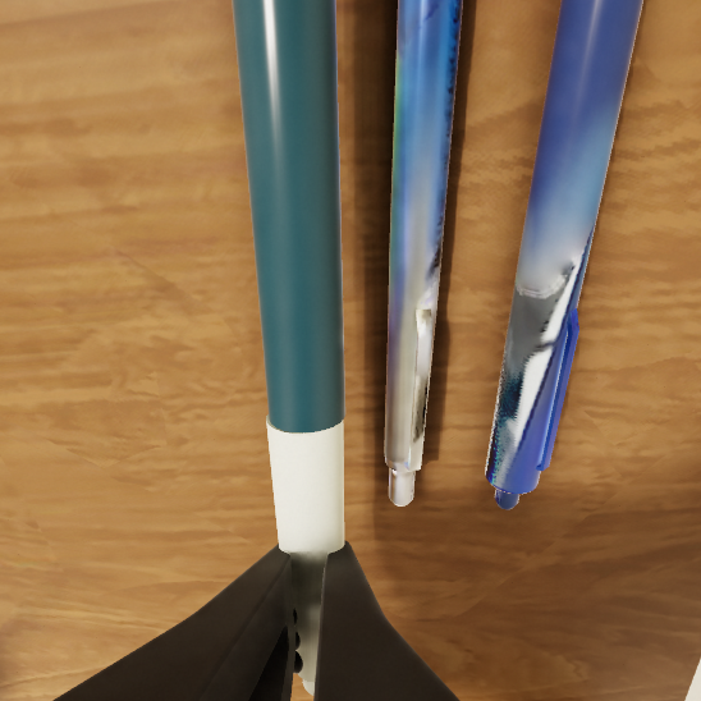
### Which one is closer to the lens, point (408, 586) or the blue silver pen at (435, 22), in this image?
the blue silver pen at (435, 22)

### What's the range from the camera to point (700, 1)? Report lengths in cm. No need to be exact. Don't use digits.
eight centimetres

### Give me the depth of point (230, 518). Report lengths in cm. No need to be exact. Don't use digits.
thirteen centimetres

